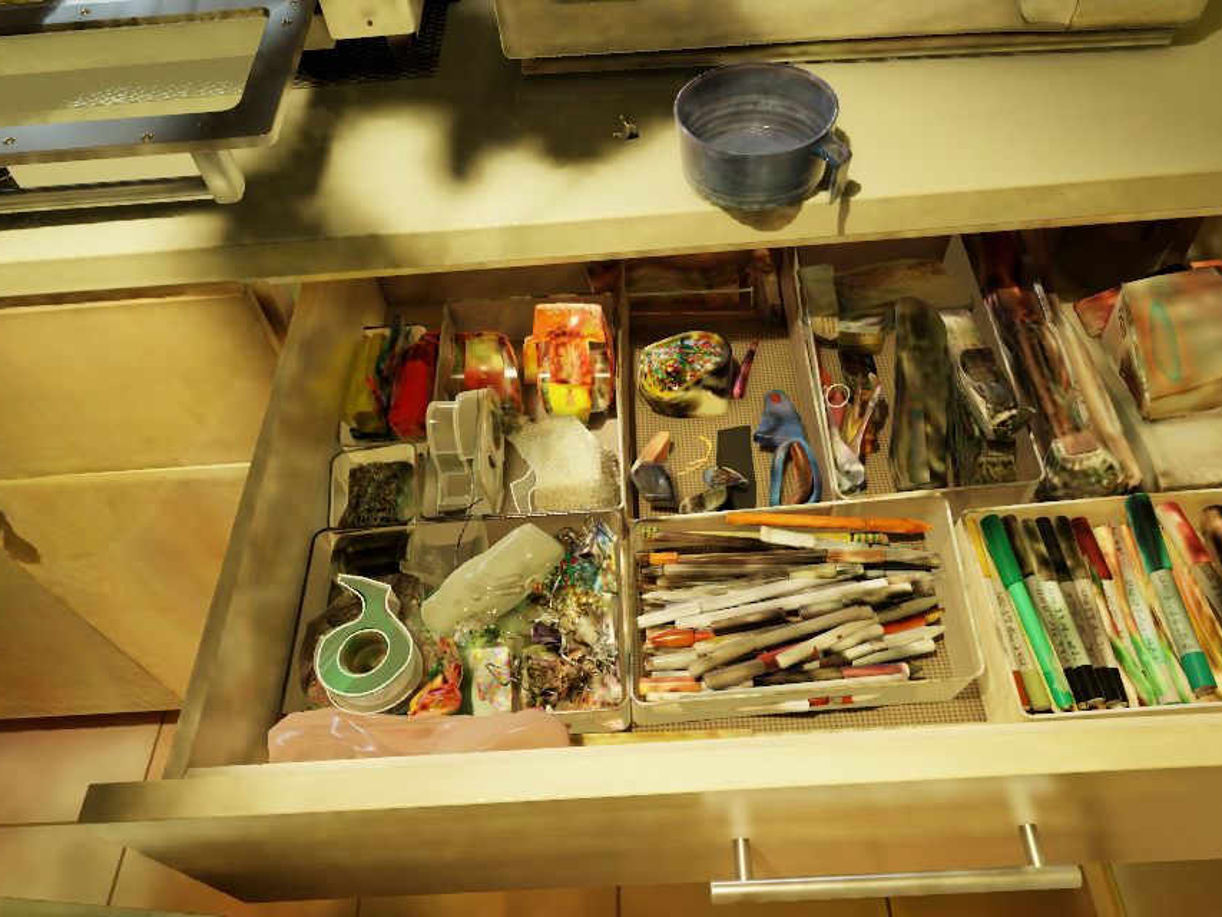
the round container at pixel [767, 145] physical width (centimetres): 10.1
